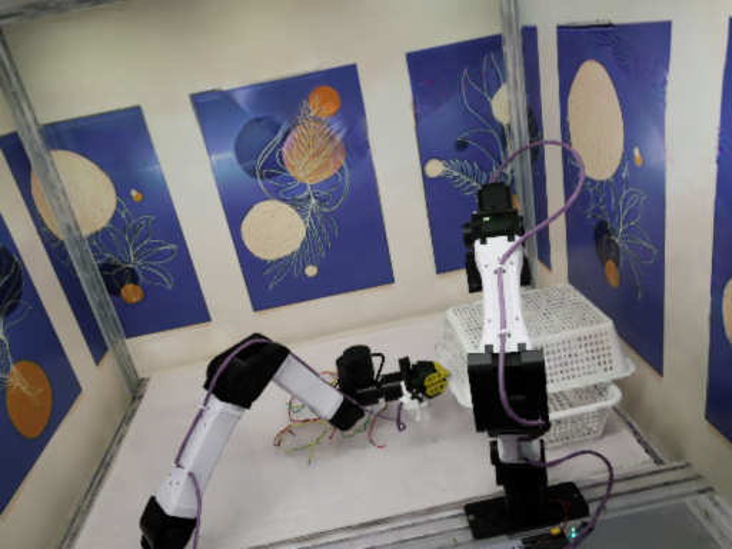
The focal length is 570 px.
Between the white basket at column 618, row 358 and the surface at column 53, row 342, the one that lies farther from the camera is the surface at column 53, row 342.
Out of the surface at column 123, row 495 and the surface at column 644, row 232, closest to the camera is the surface at column 644, row 232.
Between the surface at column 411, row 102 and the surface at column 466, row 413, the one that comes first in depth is the surface at column 466, row 413.
